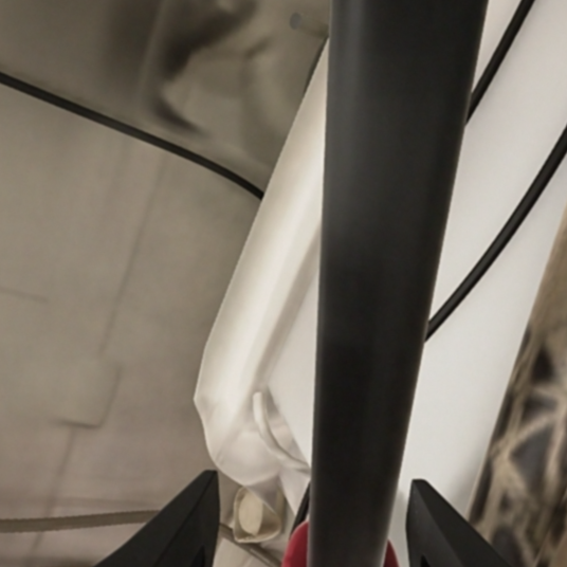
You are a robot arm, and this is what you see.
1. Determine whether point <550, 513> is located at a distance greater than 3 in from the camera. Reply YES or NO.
YES
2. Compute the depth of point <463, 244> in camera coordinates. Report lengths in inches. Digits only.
7.9
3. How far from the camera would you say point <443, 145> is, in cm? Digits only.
7.8
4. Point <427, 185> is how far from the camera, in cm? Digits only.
8.0
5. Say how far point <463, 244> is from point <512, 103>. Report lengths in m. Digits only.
0.060
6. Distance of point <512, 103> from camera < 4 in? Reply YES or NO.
NO
